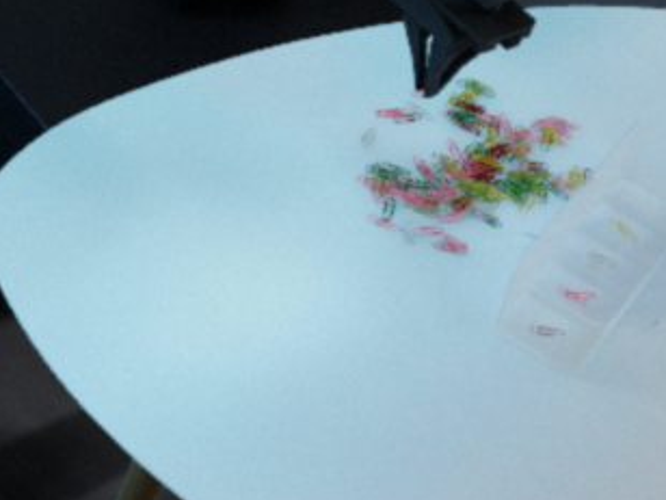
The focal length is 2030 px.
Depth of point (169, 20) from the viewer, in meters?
About 2.10m
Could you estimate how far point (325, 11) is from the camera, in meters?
About 2.19m
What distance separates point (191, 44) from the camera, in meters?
About 2.08m
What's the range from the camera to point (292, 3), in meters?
About 2.19m
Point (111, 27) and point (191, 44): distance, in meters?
About 0.08m
